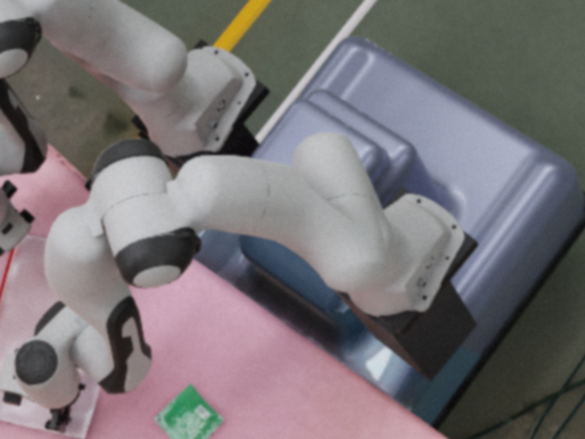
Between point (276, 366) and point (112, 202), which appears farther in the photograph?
point (276, 366)

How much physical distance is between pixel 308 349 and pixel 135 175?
0.636 m

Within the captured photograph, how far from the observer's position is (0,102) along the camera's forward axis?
2.466 meters

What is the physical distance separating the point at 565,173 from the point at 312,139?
0.840 m

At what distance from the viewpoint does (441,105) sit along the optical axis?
3172 mm

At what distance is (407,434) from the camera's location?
8.526ft

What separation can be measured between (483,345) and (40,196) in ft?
3.049

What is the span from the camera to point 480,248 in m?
3.027

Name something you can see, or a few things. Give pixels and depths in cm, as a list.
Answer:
- green flat packet (185, 425): 270.6 cm

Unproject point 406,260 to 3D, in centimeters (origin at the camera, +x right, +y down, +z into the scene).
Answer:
(18.6, 6.7, 256.4)

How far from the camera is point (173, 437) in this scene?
270.9cm

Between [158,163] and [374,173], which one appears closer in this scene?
[158,163]

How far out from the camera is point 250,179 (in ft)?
7.192

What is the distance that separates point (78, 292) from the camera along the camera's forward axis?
7.472 feet

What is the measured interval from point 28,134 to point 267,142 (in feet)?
1.495

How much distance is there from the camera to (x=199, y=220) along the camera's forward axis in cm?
218.1

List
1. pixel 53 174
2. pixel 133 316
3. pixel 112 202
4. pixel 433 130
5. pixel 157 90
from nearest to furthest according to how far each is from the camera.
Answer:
pixel 112 202
pixel 133 316
pixel 157 90
pixel 53 174
pixel 433 130

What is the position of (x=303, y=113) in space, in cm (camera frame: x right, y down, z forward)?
(1.9, -19.0, 281.6)
